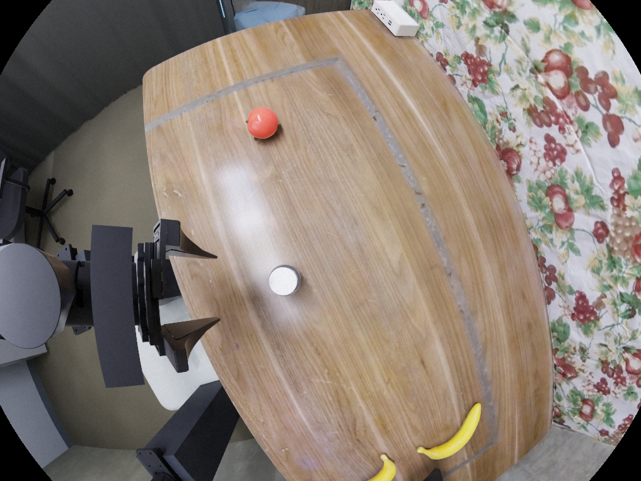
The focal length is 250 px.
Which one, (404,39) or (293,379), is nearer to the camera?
(293,379)

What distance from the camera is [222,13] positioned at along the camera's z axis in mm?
1124

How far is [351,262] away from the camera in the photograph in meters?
0.411

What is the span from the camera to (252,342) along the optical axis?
383mm

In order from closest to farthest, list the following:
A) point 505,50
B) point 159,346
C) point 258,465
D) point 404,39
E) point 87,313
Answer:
point 87,313, point 159,346, point 505,50, point 404,39, point 258,465

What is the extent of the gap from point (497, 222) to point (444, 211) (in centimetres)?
14.6

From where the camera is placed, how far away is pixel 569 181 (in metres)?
0.295

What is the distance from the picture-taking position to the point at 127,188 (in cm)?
122.6

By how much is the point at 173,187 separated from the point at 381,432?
24.43 inches

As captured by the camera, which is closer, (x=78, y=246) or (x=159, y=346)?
(x=159, y=346)

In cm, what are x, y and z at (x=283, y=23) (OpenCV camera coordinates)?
(-9.8, -57.0, 47.1)

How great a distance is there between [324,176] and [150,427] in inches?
74.33

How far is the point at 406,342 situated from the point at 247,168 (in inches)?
16.57

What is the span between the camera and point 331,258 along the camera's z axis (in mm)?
409

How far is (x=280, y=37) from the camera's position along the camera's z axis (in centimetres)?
46.3

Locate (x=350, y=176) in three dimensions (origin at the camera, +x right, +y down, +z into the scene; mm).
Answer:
(54, -114, 429)

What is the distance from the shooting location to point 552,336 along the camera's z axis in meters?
0.429
